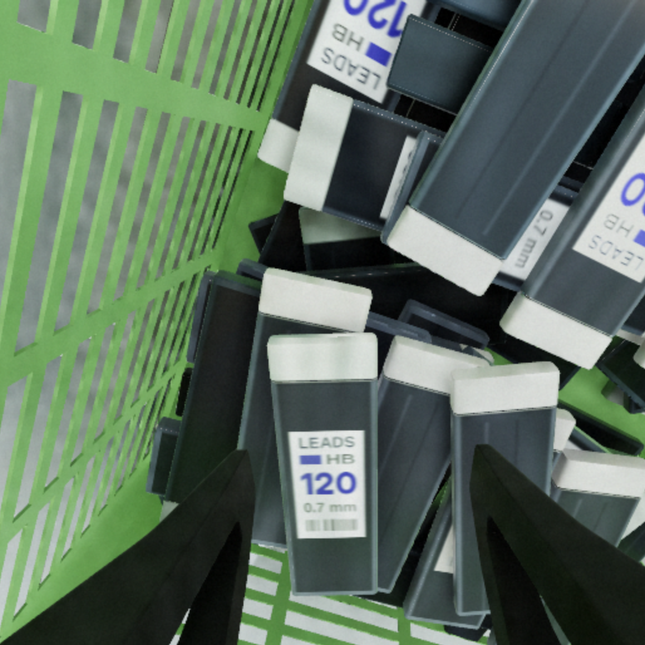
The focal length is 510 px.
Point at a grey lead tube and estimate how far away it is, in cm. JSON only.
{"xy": [313, 478], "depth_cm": 16.5}
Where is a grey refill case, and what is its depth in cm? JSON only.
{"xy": [369, 139], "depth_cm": 14.4}
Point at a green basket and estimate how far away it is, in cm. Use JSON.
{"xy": [128, 516], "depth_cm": 22.1}
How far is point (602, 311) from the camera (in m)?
0.150
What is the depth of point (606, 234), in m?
0.141
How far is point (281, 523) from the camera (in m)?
0.182
